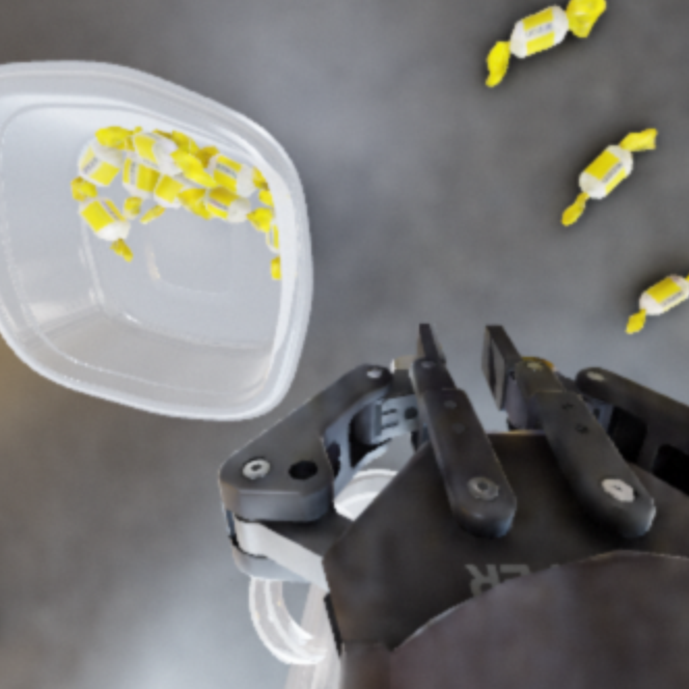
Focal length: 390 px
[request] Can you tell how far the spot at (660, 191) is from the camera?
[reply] Estimated at 18.3 centimetres.
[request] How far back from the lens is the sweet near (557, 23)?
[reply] 15.6 centimetres or so.
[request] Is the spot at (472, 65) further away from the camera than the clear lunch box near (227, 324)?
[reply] nope
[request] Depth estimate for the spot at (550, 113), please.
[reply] Its depth is about 18.2 centimetres.
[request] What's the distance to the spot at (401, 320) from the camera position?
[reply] About 25.2 centimetres.
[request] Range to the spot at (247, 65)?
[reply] Maybe 21.0 centimetres.
